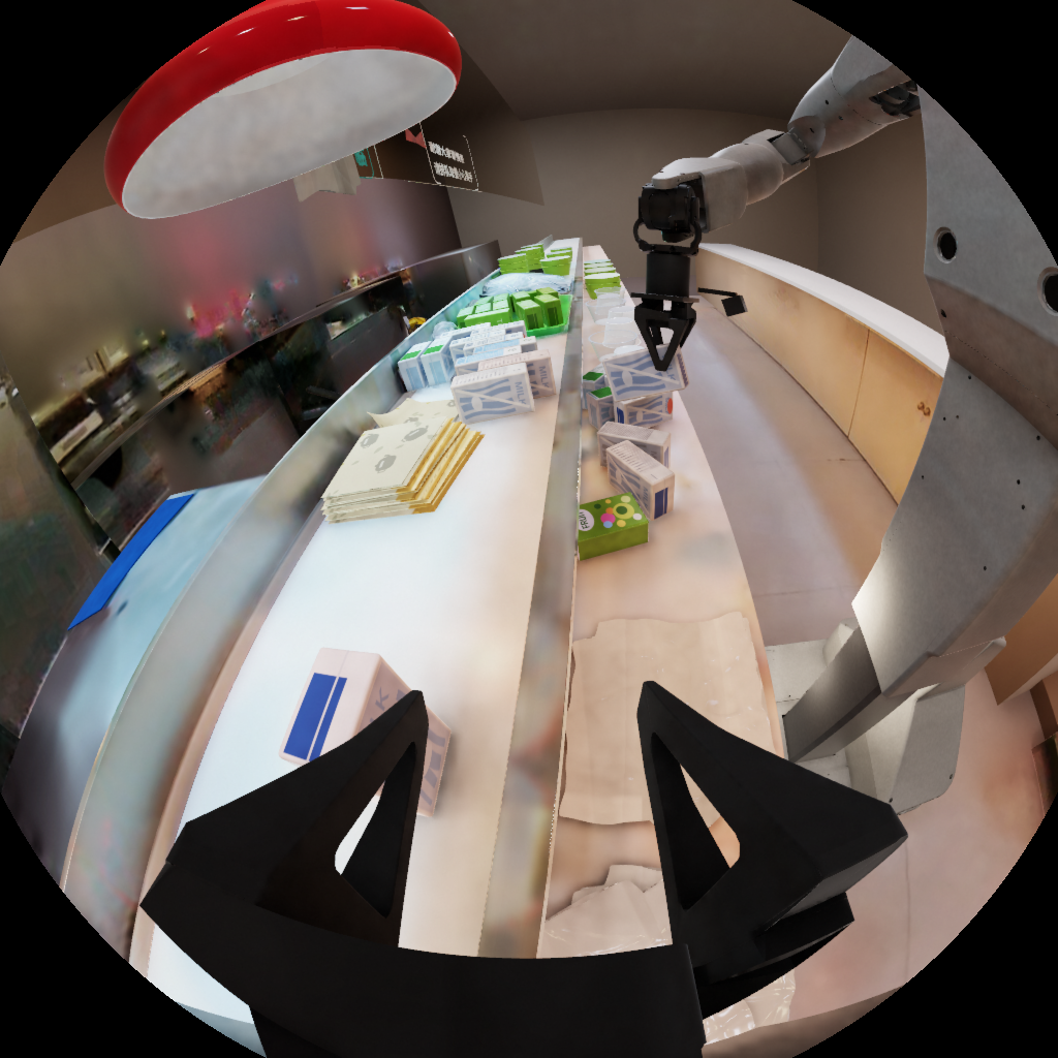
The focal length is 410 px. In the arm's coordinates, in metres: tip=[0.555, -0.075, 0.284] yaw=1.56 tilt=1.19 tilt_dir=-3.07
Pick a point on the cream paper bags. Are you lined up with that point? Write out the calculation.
Cream paper bags: pixel (407, 440)
Where the gripper would land if lowered vertically: (586, 812)
Offset right in the picture ~ -0.174 m
Offset up in the picture ~ 0.383 m
Picture right, in the arm's axes = (cos(yaw), sin(yaw)) = (cos(1.56), sin(1.56)) = (0.011, 1.000)
Picture up, in the arm's axes = (-sin(yaw), cos(yaw)) = (-1.000, 0.011)
Move = offset right * picture right + offset up * picture up = -0.174 * (0.011, 1.000) + 0.383 * (-1.000, 0.011) = (-0.385, -0.170) m
New position = tip + move = (0.555, -0.075) + (-0.385, -0.170) = (0.170, -0.245) m
Length of the move = sqrt((-0.385)**2 + (-0.170)**2) = 0.421 m
Lined up (within 0.02 m)? 0.421 >= 0.02, so no
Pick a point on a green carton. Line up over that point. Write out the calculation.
Green carton: pixel (623, 518)
Where the gripper would land if lowered vertically: (586, 812)
Offset right in the picture ~ 0.074 m
Offset up in the picture ~ 0.321 m
Picture right, in the arm's axes = (cos(yaw), sin(yaw)) = (cos(1.56), sin(1.56)) = (0.011, 1.000)
Picture up, in the arm's axes = (-sin(yaw), cos(yaw)) = (-1.000, 0.011)
Move = offset right * picture right + offset up * picture up = 0.074 * (0.011, 1.000) + 0.321 * (-1.000, 0.011) = (-0.320, 0.078) m
New position = tip + move = (0.555, -0.075) + (-0.320, 0.078) = (0.235, 0.003) m
Length of the move = sqrt((-0.320)**2 + 0.078**2) = 0.329 m
Already lined up (within 0.02 m)? 0.329 >= 0.02, so no
